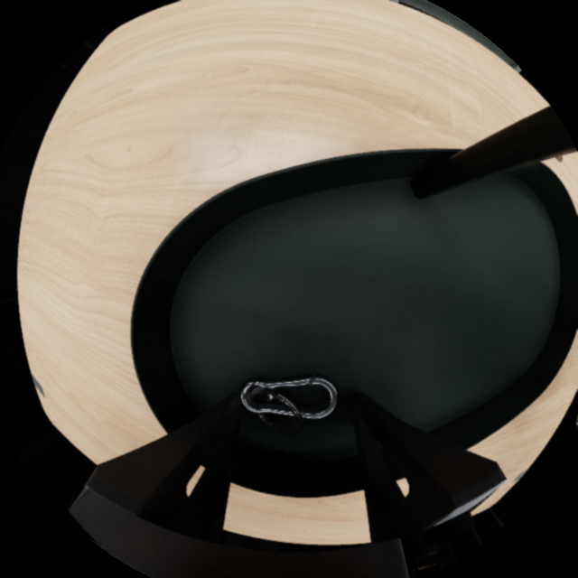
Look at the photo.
The silver carabiner keychain @ (297, 380) is at a depth of 3.7 in.
Out of the surface at (390, 274) and the surface at (368, 162), closest to the camera is the surface at (368, 162).
Between the surface at (520, 224) and the surface at (88, 378), the one more in the foreground is the surface at (520, 224).
